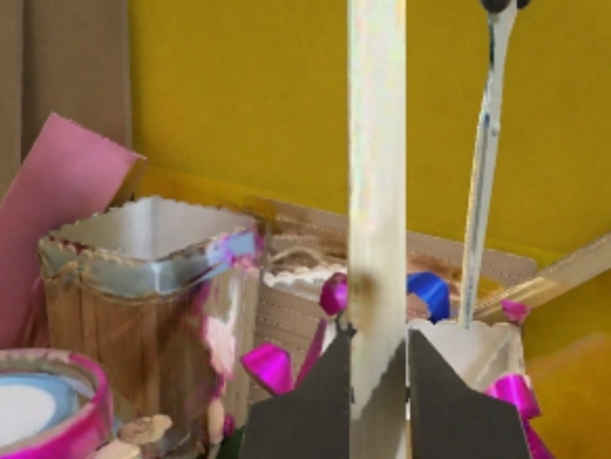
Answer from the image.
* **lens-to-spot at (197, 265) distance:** 42 cm
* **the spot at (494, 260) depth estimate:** 38 cm
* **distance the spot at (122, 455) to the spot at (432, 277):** 15 cm
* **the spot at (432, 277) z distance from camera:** 34 cm
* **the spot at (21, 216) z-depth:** 47 cm
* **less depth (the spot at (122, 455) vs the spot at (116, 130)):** the spot at (122, 455)
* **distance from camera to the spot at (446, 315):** 33 cm
